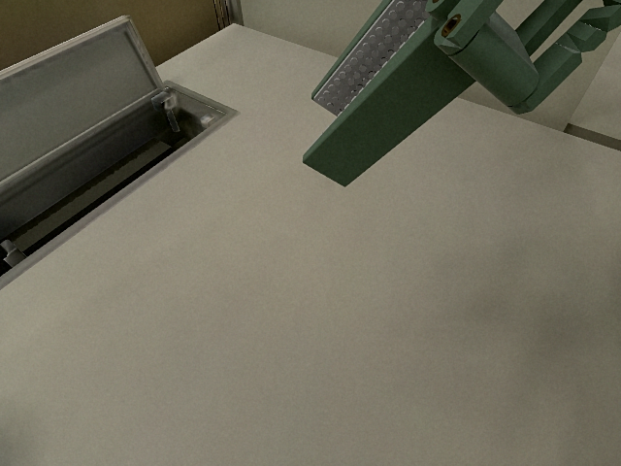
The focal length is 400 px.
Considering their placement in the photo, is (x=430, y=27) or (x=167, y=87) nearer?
(x=430, y=27)

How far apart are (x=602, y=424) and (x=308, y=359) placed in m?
0.217

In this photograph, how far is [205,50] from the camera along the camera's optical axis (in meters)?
0.641

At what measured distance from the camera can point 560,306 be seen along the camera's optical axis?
34.3cm

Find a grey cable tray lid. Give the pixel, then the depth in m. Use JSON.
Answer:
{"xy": [61, 112], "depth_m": 0.475}

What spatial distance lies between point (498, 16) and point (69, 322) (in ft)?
1.238

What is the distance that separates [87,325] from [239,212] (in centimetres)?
17.4

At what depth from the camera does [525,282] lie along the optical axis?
1.179 feet

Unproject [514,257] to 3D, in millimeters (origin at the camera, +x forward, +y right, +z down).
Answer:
(376, 194, 24)

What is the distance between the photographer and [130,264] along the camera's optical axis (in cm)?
38.1

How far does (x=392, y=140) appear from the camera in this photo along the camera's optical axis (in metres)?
0.150

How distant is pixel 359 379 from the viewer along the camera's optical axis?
0.308 metres

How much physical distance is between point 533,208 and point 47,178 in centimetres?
56.8

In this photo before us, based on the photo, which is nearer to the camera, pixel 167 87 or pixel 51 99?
pixel 51 99

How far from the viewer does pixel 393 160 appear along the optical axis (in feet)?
1.528

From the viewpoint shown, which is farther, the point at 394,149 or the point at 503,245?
the point at 394,149

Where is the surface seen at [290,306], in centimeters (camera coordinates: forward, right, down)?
(34.9, -1.8, 6.5)

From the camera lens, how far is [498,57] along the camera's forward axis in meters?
0.099
